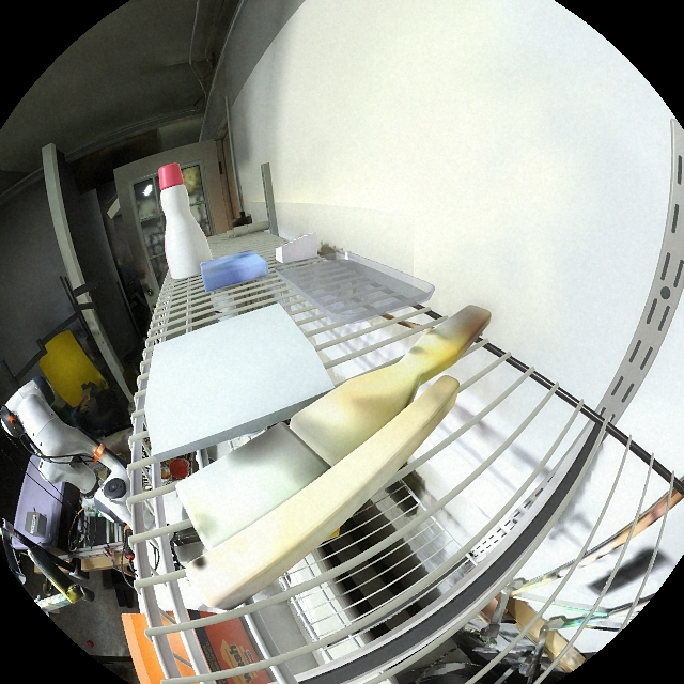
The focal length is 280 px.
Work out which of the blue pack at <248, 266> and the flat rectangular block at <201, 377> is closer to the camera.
The flat rectangular block
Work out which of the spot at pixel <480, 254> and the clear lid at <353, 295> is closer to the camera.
The spot at pixel <480, 254>
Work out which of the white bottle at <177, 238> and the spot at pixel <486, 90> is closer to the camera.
The spot at pixel <486, 90>
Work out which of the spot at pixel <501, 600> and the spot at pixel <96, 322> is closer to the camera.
The spot at pixel <501, 600>
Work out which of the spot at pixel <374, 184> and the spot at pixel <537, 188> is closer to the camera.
The spot at pixel <537, 188>
